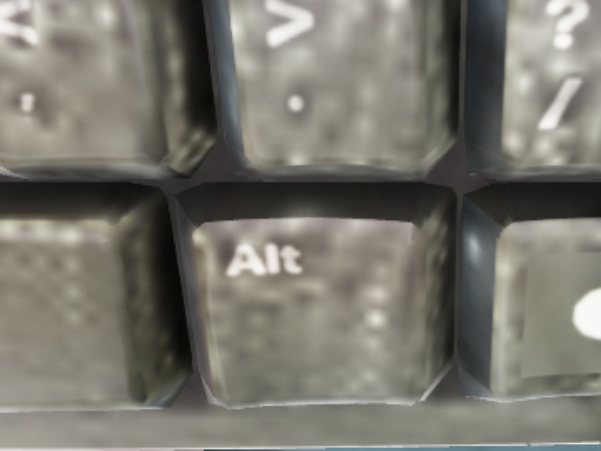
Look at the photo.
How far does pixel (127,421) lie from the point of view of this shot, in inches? 3.3
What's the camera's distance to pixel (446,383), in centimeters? 7.6
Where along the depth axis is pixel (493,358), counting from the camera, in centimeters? 6.8
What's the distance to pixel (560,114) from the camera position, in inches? 2.2
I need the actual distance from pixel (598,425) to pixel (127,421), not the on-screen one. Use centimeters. 4.5
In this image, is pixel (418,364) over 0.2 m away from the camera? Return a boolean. False
